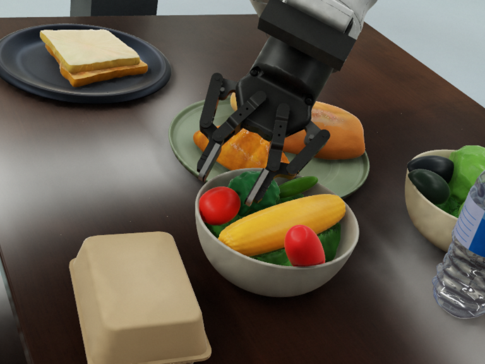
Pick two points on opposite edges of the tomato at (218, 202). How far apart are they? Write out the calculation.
Real size ≈ 3.8 cm
Opposite edges: (213, 187), (225, 223)
Size in the image = √((225 − 213)² + (223 − 187)²) = 38 px
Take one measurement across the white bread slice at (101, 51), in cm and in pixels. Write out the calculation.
Real size ≈ 11.9 cm
Opposite edges: (53, 51), (135, 51)
Size in the image = 135 − 53 = 82 px
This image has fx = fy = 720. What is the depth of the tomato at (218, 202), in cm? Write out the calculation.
Distance = focal length × real size / size in the image = 720 × 3.8 / 38 = 72.0 cm
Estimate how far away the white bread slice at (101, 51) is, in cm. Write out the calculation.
Distance = focal length × real size / size in the image = 720 × 11.9 / 82 = 104.5 cm
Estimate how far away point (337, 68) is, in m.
0.693
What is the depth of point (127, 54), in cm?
106.1
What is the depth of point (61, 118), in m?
0.945
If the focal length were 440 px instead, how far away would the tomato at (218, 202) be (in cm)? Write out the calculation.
Distance = focal length × real size / size in the image = 440 × 3.8 / 38 = 44.0 cm
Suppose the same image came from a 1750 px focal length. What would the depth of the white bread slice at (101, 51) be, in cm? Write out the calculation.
Distance = focal length × real size / size in the image = 1750 × 11.9 / 82 = 254.0 cm
